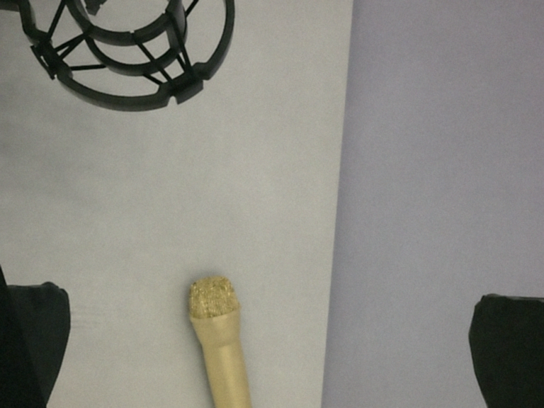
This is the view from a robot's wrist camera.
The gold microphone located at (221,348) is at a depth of 58.7 centimeters.
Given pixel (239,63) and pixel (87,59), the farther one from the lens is pixel (239,63).
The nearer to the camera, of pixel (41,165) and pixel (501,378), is pixel (501,378).
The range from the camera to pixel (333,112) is 78.1 centimeters.
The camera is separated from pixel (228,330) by 58.4 centimeters.
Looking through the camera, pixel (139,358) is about 56.9 centimeters away.
